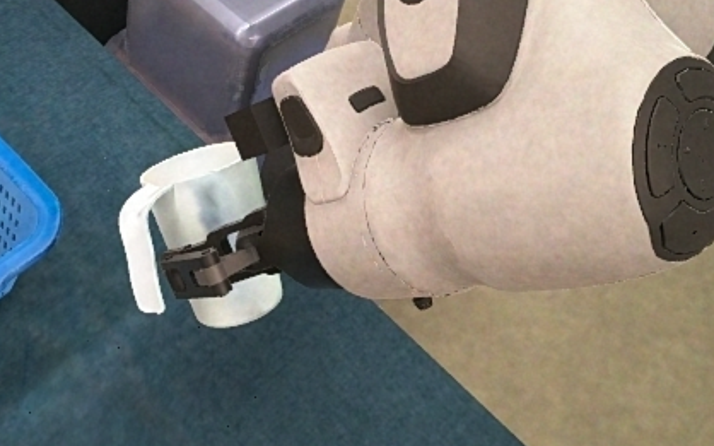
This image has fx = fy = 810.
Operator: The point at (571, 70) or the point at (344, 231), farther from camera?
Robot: It would be the point at (344, 231).
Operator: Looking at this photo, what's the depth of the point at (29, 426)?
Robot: The camera is 22.5 in from the point at (29, 426).
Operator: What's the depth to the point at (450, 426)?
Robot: Looks like 26.3 in.
